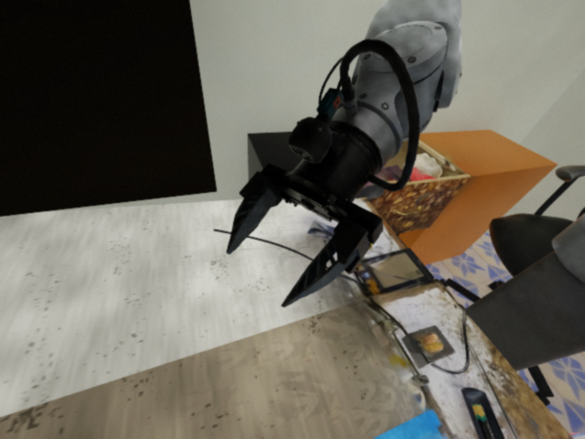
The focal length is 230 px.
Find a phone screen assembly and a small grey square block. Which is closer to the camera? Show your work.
Phone screen assembly: at (395, 275), depth ≈ 42.9 cm
Small grey square block: at (420, 346), depth ≈ 32.5 cm
Compare the depths: 32.5 < 42.9
Answer: small grey square block
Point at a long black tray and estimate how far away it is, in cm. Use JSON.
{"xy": [470, 393], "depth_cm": 30.6}
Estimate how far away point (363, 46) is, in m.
0.15
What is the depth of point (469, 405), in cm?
28.3
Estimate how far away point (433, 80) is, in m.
0.22
